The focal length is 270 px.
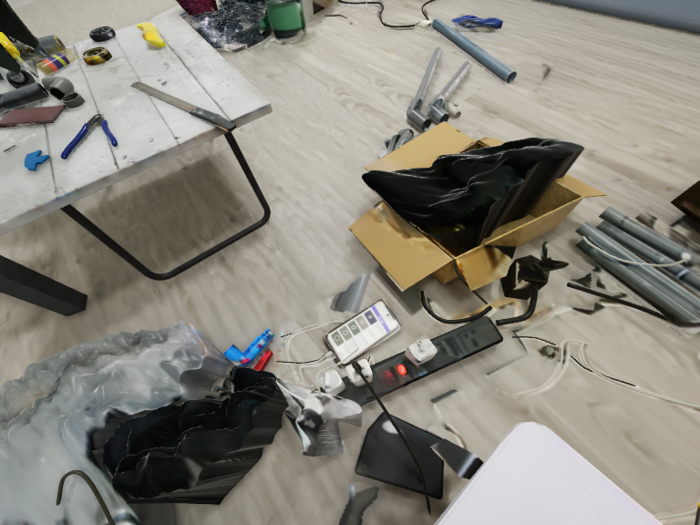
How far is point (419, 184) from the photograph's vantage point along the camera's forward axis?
22.94 inches

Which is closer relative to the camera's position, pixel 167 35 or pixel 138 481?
pixel 138 481

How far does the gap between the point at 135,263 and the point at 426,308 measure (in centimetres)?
65.3

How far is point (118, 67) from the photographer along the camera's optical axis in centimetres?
61.8

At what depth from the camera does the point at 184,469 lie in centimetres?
34.0

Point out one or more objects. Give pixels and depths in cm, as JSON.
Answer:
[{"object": "phone", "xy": [355, 332], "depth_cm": 57.7}, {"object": "folded reddish brown sandpaper", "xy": [29, 117], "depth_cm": 52.0}, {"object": "striped beige cylinder", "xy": [58, 59], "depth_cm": 62.5}, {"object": "long grey pipe", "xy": [482, 57], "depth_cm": 108.2}, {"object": "black power strip", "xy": [377, 375], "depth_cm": 50.4}, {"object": "black bag", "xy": [181, 454], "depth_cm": 34.6}]

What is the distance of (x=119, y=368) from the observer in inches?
17.20

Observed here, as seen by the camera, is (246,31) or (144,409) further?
(246,31)

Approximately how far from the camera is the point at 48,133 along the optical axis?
49.8cm

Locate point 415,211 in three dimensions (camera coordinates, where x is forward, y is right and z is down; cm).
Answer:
(55.6, 13.2, -10.4)

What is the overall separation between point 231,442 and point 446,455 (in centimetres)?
28.1

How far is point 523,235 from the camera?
23.94 inches

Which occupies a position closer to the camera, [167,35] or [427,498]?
[427,498]

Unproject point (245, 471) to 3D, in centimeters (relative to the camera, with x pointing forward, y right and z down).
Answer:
(46.1, -17.5, 35.1)

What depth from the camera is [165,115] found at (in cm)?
50.0

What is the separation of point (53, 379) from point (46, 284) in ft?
0.938

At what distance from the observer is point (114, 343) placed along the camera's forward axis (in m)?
0.477

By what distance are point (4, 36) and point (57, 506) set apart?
89.5cm
